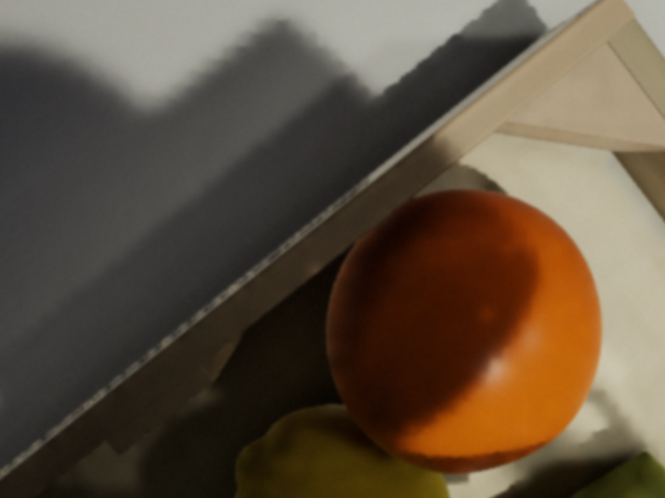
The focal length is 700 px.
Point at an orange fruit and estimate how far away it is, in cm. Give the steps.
Position in the image: (449, 281)
Edge pixels: (464, 190), (464, 473)
Size in pixels = 473 - 190 = 283 px
Actual size ≈ 6.7 cm
Distance from the camera = focal length × actual size / size in pixels = 700 × 6.7 / 283 = 16.6 cm
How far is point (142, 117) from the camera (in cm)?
21.9
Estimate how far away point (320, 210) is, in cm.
22.2
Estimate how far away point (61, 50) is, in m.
0.216
